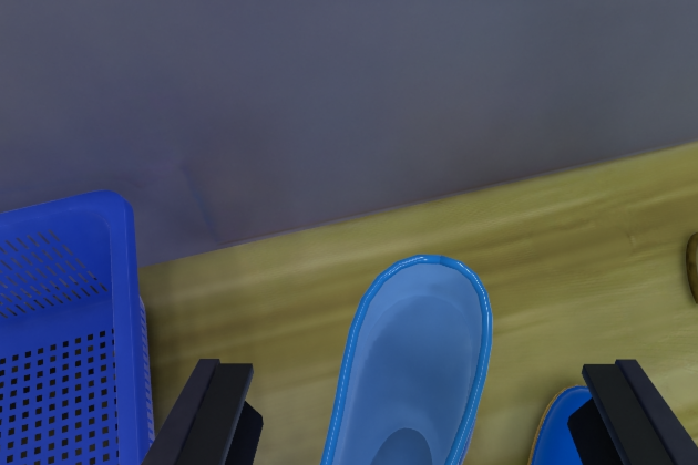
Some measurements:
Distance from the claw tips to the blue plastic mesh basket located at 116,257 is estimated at 25.1 cm.
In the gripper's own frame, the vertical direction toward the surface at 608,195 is down.
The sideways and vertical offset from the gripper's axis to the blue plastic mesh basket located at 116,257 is 17.5 cm left and 7.3 cm down.
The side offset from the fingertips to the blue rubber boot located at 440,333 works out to 0.9 cm right.
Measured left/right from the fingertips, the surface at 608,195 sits 19.3 cm right.
